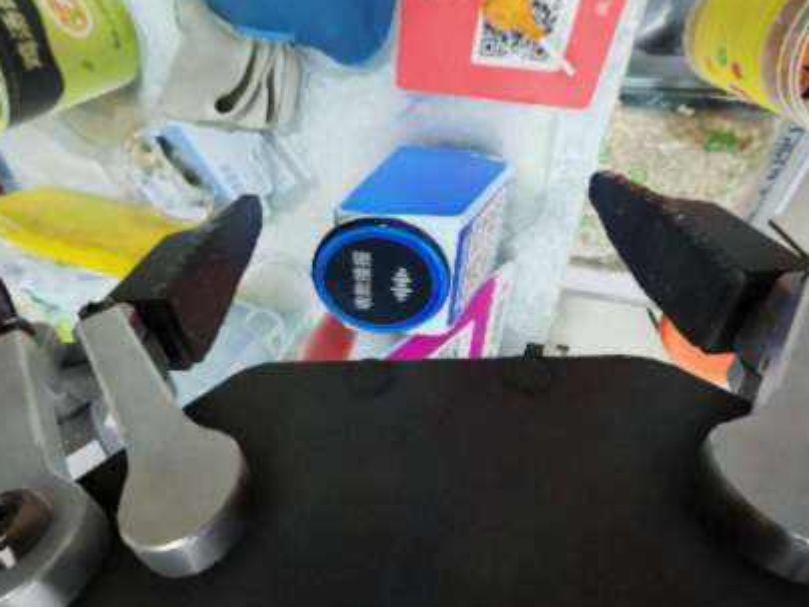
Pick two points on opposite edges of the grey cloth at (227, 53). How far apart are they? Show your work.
Real size ≈ 7.8 cm
Edges: (178, 46), (302, 64)
Apparent size = √((302 - 178)² + (64 - 46)²) = 125 px
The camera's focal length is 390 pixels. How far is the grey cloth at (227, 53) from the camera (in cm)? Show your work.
Depth = focal length × real size / apparent size = 390 × 7.8 / 125 = 24.3 cm
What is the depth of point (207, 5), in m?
0.240
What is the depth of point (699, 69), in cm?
41.3
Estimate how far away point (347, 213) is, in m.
0.191
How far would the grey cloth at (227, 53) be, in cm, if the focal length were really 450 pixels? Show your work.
Depth = focal length × real size / apparent size = 450 × 7.8 / 125 = 28.1 cm
